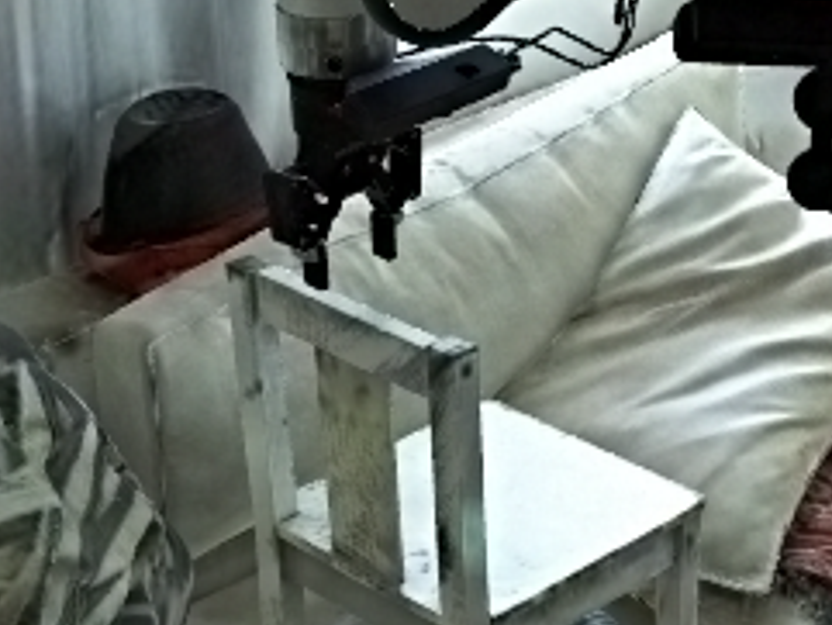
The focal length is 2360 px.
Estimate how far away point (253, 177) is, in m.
2.329
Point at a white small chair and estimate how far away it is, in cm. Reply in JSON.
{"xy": [519, 540], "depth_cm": 197.8}
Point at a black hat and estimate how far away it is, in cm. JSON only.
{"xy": [163, 160], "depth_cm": 223.0}
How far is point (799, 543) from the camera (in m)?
2.308
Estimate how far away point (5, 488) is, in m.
1.882
